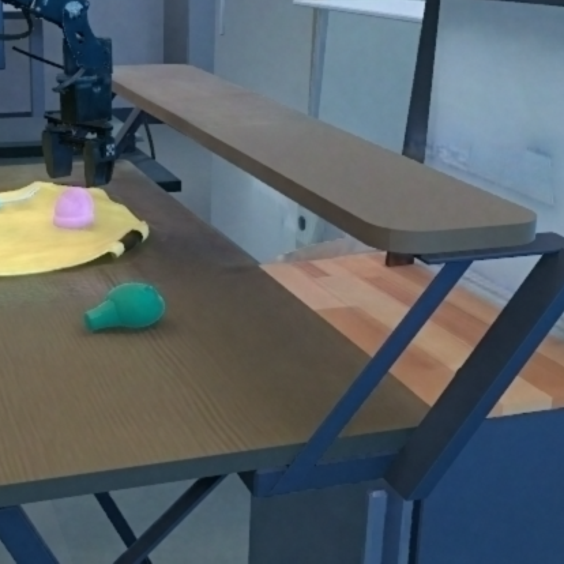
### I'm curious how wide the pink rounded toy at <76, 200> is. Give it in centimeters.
~3.9 centimetres

